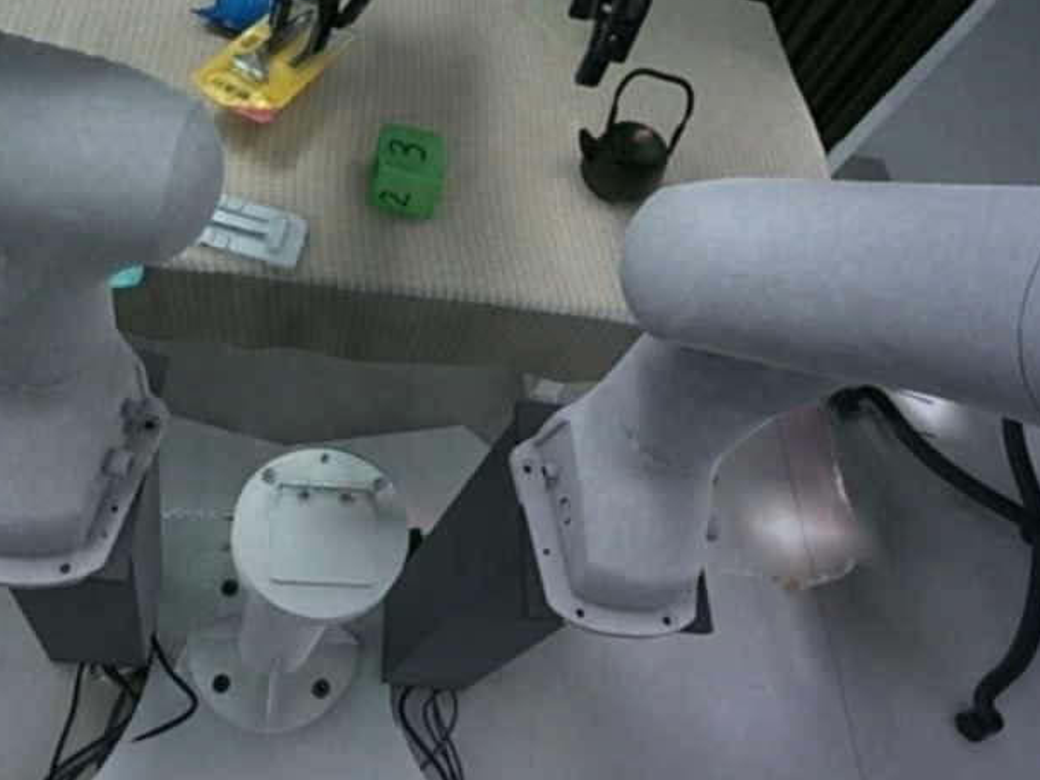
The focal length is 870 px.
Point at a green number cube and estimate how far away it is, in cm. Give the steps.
Position in the image: (405, 170)
Opposite edges: (398, 212), (417, 128)
Span in the image = √((417 - 398)² + (212 - 128)²) = 86 px
Actual span ≈ 9.1 cm
Distance = focal length × actual span / span in the image = 870 × 9.1 / 86 = 92.1 cm
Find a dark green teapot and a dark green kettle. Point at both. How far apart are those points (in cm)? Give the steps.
Dark green teapot: at (631, 144), depth ≈ 99.0 cm
Dark green kettle: at (603, 163), depth ≈ 100.1 cm
Difference in the image plane ≈ 3.4 cm
Depth difference = 100.1 - 99.0 = 1.1 cm
Straight-line distance = √(difference in the image plane² + depth difference²) = √(3.4² + 1.1²) = 3.6 cm
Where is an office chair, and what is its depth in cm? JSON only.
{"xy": [982, 715], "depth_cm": 152.5}
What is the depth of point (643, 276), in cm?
51.7
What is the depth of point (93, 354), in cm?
61.9
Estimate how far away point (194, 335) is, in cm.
98.5
